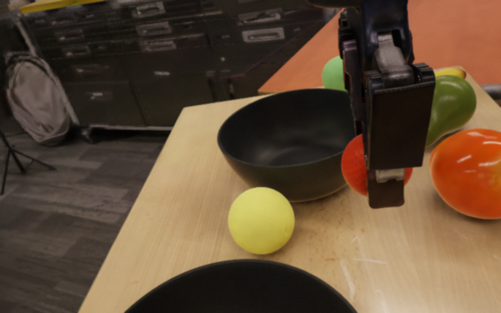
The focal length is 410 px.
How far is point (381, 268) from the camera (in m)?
0.335
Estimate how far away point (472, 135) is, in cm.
33.4
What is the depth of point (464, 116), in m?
0.446
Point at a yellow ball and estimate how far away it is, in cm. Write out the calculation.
Position in the image: (254, 225)
Edge pixels: (261, 187), (261, 254)
Size in pixels = 254 - 187 = 67 px
Real size: about 5.8 cm
Distance = focal length * real size / size in pixels = 410 * 5.8 / 67 = 35.5 cm
